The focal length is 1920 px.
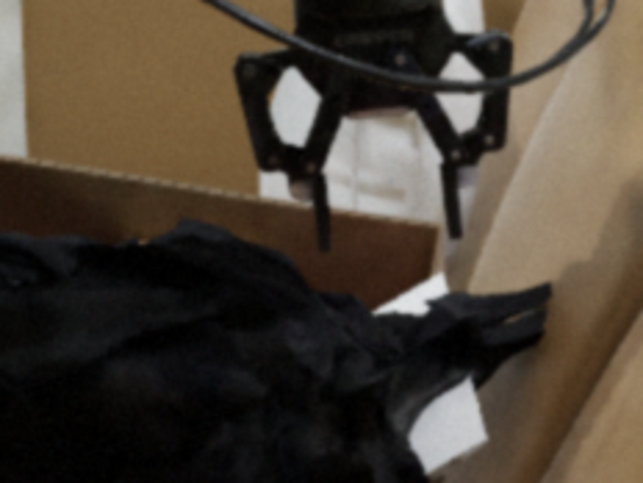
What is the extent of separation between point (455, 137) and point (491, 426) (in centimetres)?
21.7

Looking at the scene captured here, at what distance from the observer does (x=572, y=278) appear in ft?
3.531

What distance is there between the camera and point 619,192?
107.7 cm

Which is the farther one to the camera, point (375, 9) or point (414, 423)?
point (414, 423)

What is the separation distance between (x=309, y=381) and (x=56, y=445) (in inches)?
5.72

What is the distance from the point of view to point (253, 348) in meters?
1.034

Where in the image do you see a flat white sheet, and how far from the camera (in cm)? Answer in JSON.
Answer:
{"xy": [444, 439], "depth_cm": 104.4}

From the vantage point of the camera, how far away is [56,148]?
222.6 cm

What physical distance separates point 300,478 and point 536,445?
0.415 feet

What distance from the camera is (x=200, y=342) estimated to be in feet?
3.340

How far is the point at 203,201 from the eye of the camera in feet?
4.232

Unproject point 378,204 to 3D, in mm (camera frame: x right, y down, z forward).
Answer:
(47, -31, 1594)

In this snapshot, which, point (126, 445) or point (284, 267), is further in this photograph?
point (284, 267)

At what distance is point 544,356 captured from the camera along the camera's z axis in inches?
41.63

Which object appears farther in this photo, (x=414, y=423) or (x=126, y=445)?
(x=414, y=423)

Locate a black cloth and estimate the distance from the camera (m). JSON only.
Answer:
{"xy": [153, 356], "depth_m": 1.003}

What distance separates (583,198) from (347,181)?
0.460 meters

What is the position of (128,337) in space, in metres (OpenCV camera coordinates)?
(-0.099, 0.049, 0.997)

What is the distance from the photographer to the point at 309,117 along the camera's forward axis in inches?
64.45
